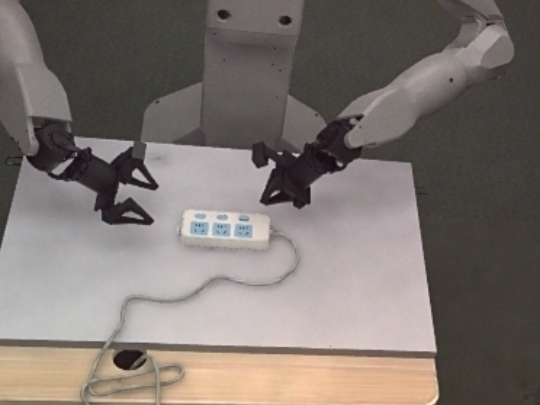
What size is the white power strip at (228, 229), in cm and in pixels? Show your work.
Physical size ≈ 18.9 cm
Edges: (178, 227), (277, 232)
Apparent size = √((277 - 178)² + (232 - 227)²) = 99 px
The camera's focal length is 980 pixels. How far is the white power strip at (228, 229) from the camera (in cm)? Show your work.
Distance from the camera = focal length · physical size / apparent size = 980 · 18.9 / 99 = 187.1 cm
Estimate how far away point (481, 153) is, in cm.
325.7
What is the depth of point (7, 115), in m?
1.718
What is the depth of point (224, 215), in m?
1.918
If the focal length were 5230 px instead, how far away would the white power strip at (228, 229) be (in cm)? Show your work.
Distance from the camera = focal length · physical size / apparent size = 5230 · 18.9 / 99 = 998.5 cm
